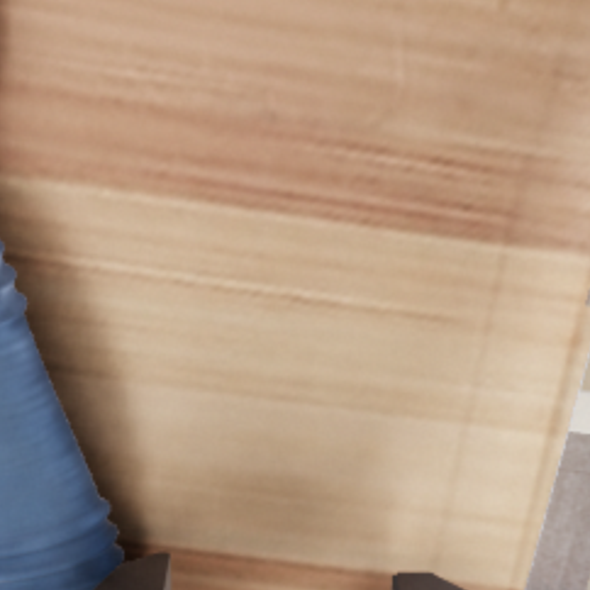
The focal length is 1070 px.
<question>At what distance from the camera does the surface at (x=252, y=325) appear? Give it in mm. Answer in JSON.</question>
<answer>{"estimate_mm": 166}</answer>
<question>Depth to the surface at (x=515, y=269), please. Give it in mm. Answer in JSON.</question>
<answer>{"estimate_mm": 165}</answer>
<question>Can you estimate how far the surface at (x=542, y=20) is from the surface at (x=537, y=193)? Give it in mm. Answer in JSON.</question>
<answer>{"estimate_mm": 25}</answer>
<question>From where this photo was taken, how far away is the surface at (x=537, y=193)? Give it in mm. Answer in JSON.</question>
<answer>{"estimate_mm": 162}</answer>
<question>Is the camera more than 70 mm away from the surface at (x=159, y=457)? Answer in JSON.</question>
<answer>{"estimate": true}</answer>
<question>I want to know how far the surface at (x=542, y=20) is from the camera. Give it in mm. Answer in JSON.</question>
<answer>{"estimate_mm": 154}</answer>
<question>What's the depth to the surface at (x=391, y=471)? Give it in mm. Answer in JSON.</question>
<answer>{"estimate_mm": 175}</answer>
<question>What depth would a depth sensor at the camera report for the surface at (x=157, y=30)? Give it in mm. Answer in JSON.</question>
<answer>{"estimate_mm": 152}</answer>
